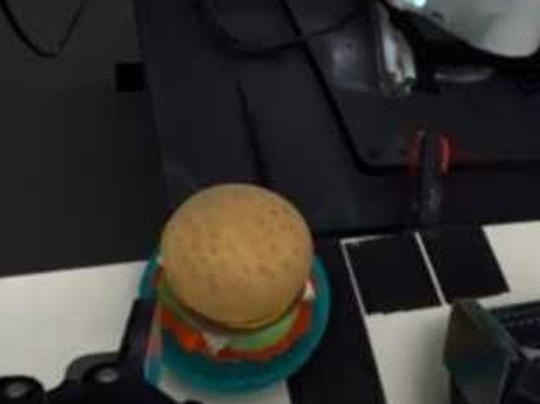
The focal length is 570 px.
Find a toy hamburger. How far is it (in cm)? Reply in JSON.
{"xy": [253, 305], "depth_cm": 22.9}
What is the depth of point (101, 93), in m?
1.447
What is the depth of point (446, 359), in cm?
15.8
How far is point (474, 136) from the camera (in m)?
0.415
